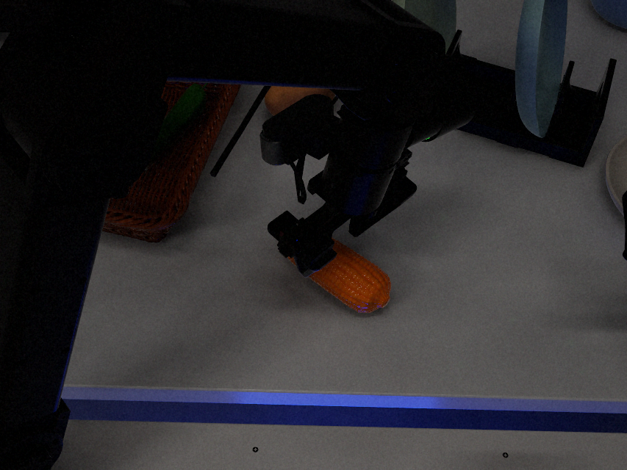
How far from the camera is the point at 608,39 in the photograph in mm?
1133

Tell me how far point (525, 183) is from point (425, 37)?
0.407 meters

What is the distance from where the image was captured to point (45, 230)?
459 millimetres

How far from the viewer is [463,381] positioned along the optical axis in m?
0.756

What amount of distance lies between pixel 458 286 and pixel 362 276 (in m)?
0.117

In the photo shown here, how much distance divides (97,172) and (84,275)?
94mm

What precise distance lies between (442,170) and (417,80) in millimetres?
367

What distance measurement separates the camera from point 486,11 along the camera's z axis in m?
1.160

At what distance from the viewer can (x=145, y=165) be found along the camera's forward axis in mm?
453

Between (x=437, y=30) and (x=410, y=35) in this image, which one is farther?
(x=437, y=30)

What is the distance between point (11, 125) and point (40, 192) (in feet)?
0.131

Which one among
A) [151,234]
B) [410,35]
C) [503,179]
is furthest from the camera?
[503,179]

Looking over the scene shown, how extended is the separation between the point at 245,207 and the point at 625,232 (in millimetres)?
391

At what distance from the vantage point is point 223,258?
0.835 m

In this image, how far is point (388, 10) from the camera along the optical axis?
1.911 ft

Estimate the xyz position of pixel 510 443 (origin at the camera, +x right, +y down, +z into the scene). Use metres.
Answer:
(0.176, 0.186, 0.724)

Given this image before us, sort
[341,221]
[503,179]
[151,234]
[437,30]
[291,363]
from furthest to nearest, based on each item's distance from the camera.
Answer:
[437,30] → [503,179] → [151,234] → [291,363] → [341,221]

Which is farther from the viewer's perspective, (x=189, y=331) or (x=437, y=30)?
(x=437, y=30)

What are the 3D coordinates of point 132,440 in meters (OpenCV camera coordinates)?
(-0.156, 0.178, 0.706)

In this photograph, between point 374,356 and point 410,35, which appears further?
point 374,356

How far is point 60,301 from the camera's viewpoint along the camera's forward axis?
19.79 inches

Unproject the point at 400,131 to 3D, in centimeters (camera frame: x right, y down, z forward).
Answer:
(6.6, -7.9, 62.2)

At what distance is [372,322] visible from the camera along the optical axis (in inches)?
31.23
